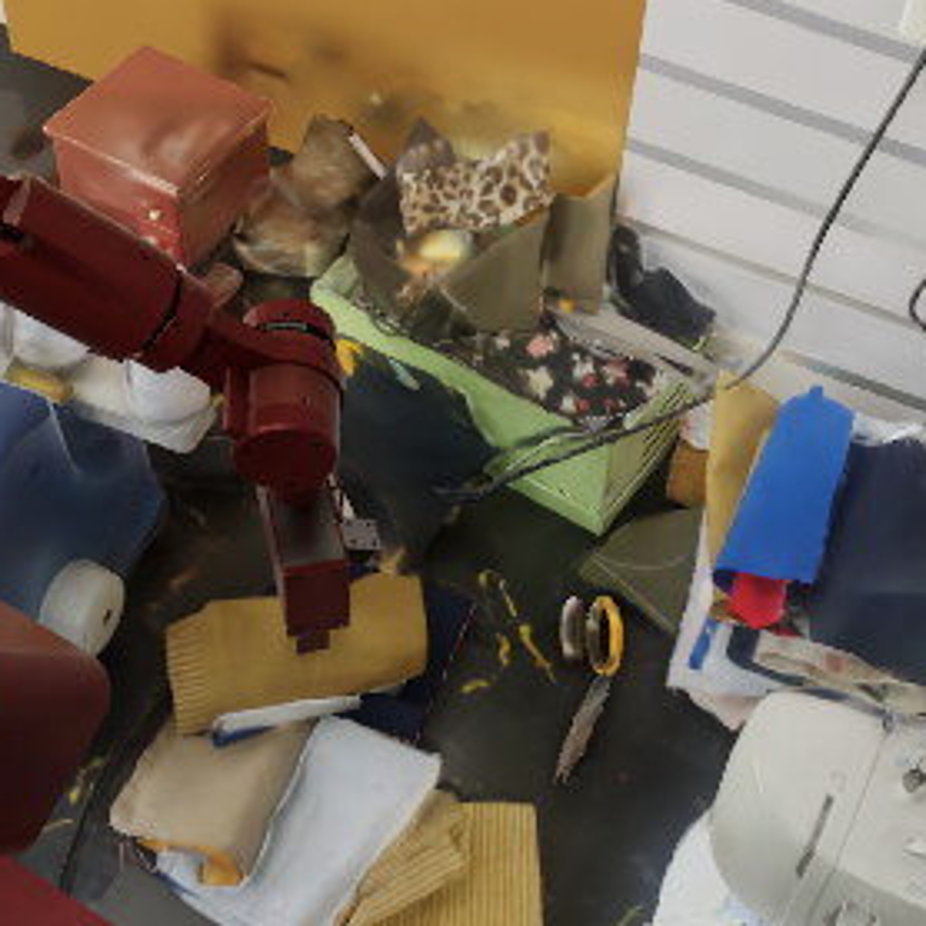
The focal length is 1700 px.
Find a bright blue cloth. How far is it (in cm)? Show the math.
Position in the image: (761, 531)
Endpoints: (749, 480), (829, 512)
Apparent span = sqrt((829 - 749)^2 + (512 - 480)^2) = 86 px
Actual span ≈ 6.7 cm
Distance = focal length * actual span / apparent span = 1700 * 6.7 / 86 = 132.4 cm
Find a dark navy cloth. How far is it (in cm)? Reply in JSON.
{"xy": [914, 517], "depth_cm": 126.2}
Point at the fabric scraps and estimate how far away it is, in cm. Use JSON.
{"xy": [431, 214], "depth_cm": 141.9}
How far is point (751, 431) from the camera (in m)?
1.324
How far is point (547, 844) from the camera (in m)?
1.237
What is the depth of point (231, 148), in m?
1.378
